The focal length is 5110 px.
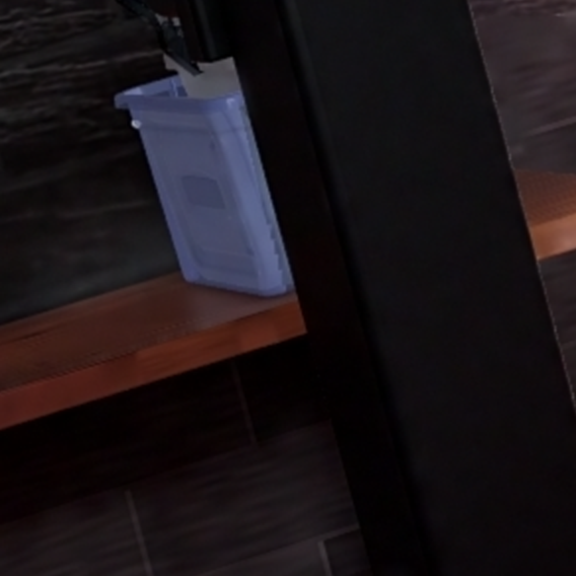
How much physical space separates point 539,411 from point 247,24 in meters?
0.374

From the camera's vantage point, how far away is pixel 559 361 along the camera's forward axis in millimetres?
3939

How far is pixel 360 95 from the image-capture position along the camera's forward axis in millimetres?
3879

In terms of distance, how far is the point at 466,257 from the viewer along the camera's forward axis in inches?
153.97

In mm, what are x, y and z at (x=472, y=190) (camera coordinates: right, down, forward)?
(141, -75, 3909)

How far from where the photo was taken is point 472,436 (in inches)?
154.34

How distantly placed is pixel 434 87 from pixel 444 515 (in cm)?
32.8

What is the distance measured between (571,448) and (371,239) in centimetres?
23.0

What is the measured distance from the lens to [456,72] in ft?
12.796

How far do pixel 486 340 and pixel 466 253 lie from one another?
0.226 feet

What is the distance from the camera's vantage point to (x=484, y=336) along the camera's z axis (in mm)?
3918

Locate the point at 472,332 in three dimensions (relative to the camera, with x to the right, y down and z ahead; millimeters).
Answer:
(141, 34, 3915)

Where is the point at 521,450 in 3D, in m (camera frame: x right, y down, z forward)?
(0.180, 0.125, 3.932)

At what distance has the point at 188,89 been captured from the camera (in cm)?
461.3

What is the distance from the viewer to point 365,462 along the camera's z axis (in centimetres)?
400.2

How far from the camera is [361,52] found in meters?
3.877
